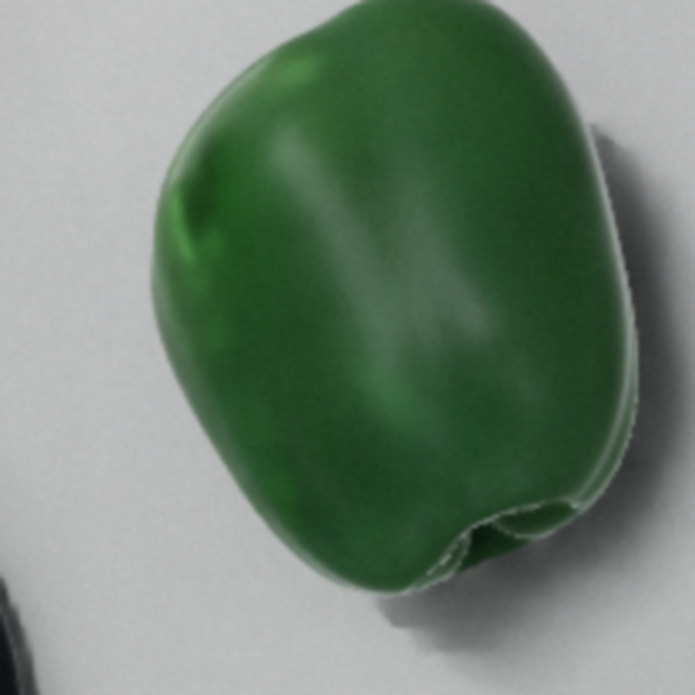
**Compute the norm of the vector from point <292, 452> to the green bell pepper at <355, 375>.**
1.6 cm

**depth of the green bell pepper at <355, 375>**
23.1 cm

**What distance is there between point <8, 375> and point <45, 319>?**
1.7 cm

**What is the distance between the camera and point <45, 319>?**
36.8 cm

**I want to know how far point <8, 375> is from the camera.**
37.1 cm

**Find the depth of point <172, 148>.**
35.8 cm

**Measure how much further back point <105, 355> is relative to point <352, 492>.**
11.9 cm

